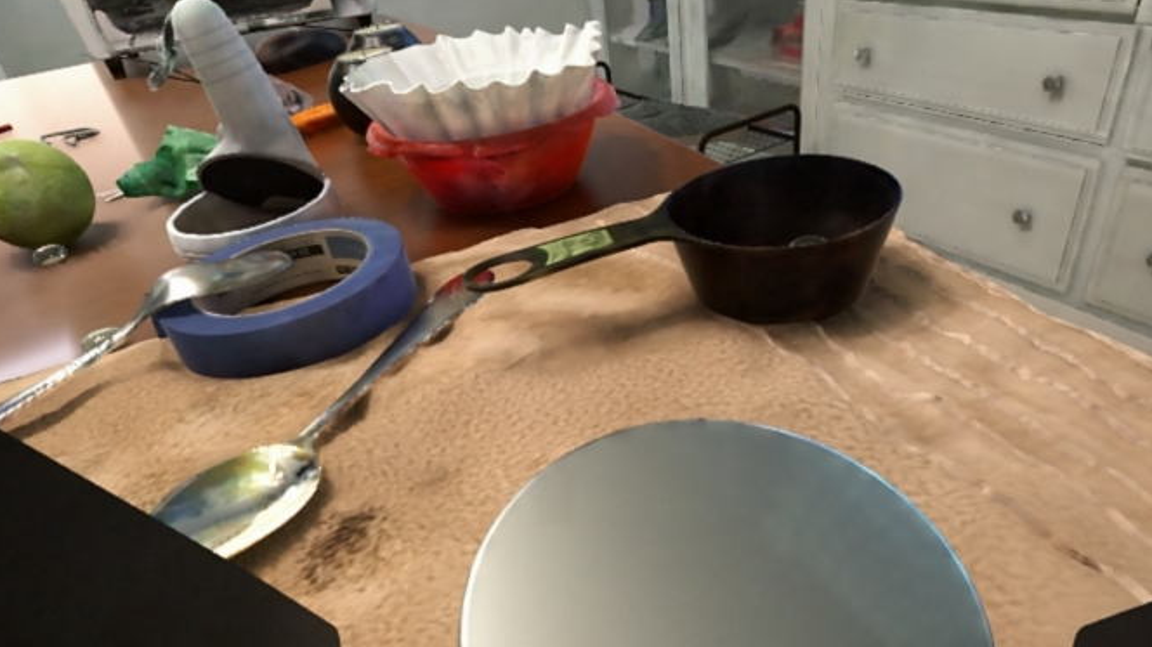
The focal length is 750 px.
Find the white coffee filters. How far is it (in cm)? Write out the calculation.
Pixel: (441, 101)
Endpoints: (350, 100), (594, 68)
Size in pixels = sqrt((594 - 350)**2 + (100 - 68)**2) = 246 px
True size ~ 13.0 cm
Distance from the camera = focal length * true size / size in pixels = 750 * 13.0 / 246 = 39.6 cm
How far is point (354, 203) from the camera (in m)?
0.473
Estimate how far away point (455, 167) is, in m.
0.399
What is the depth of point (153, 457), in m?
0.266
